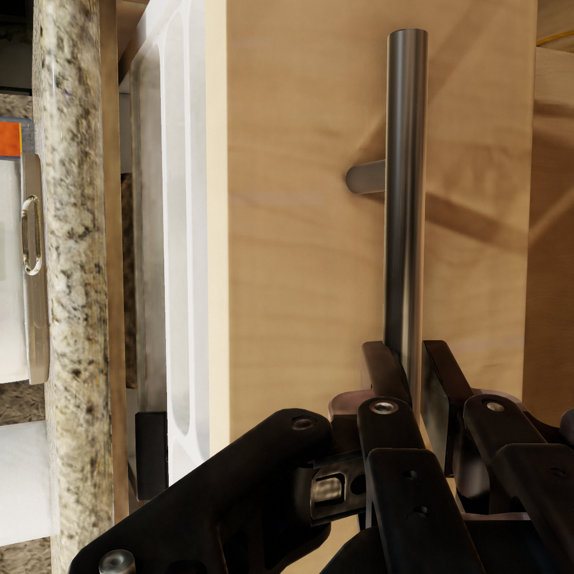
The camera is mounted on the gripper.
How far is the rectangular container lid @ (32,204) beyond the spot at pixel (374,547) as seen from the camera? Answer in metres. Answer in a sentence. Along the optical axis, the rectangular container lid @ (32,204) is offset behind the spot at pixel (374,547) by 0.380 meters.
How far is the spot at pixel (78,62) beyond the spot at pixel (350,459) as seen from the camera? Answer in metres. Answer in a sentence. Along the optical axis, the spot at pixel (78,62) is offset behind the spot at pixel (350,459) by 0.265 meters.
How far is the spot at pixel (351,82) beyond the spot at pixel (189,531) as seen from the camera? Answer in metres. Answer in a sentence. Along the optical axis, the spot at pixel (351,82) is offset behind the spot at pixel (189,531) by 0.089 meters.
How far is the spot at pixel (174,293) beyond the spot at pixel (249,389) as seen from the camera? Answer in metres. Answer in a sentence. Along the optical axis, the spot at pixel (174,293) is offset behind the spot at pixel (249,389) by 0.231 meters.
